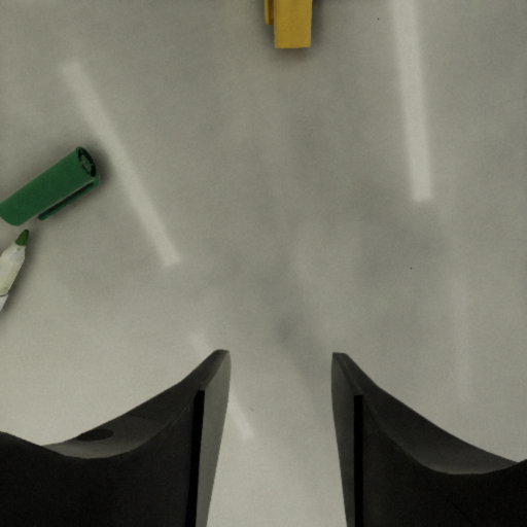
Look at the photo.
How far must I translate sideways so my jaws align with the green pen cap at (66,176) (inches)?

left: 3.1 inches

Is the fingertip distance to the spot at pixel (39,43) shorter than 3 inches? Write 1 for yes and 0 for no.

0

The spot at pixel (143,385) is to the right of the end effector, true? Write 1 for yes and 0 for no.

0

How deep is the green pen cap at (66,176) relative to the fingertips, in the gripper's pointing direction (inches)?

1.3 inches

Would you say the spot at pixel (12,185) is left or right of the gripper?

left

